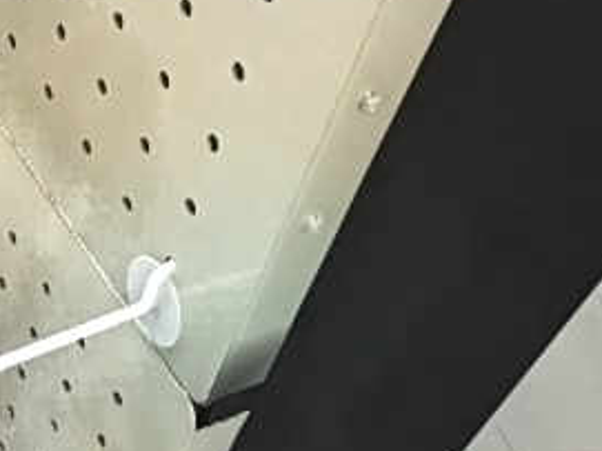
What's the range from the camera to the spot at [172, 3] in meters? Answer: The depth is 0.411 meters.
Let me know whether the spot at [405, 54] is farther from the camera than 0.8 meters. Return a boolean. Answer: False
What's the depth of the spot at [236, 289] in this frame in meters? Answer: That's 0.424 meters.
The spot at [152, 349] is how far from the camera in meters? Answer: It's roughly 0.479 meters from the lens.
